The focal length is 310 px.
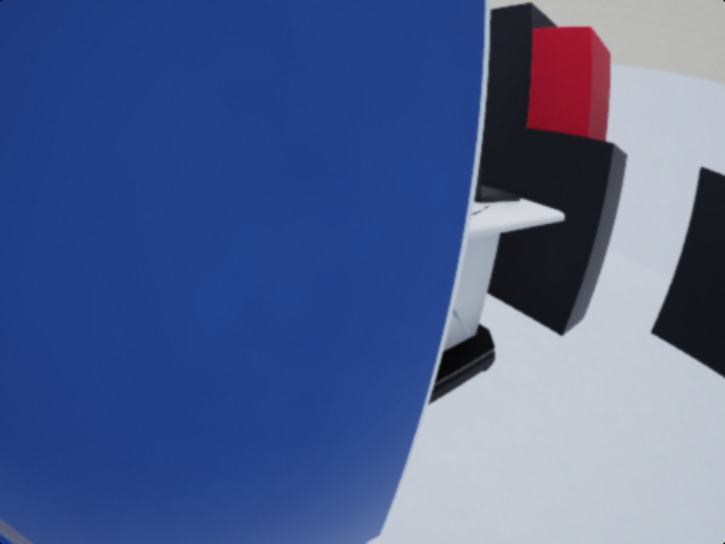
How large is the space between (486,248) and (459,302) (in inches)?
8.85

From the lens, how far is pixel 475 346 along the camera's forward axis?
4.065 ft

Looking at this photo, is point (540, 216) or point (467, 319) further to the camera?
point (467, 319)

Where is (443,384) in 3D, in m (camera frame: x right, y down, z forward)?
(0.300, 0.415, 1.072)

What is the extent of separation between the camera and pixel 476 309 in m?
1.22

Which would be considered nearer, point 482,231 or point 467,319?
point 482,231

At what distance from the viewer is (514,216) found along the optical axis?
0.79 m

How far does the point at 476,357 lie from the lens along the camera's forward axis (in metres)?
1.17

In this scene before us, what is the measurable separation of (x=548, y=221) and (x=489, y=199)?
215mm

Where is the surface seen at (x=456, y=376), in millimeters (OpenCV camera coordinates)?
(360, 398, 1110)

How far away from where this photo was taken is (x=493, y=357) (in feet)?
4.08

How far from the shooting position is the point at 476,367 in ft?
3.85

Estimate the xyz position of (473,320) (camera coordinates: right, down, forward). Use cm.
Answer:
(46.8, 20.6, 124.5)

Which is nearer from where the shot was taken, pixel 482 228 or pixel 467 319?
pixel 482 228

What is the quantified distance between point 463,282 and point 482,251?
134 millimetres

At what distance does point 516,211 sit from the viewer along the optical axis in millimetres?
845

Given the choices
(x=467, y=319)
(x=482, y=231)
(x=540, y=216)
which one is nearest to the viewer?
(x=482, y=231)

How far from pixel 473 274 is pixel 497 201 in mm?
291

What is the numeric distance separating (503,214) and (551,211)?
0.990 ft

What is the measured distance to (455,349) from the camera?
122.2 centimetres

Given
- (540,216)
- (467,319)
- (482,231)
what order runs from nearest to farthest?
(482,231), (540,216), (467,319)

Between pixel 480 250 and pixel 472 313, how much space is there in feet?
0.95

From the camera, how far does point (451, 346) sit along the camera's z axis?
4.006 ft
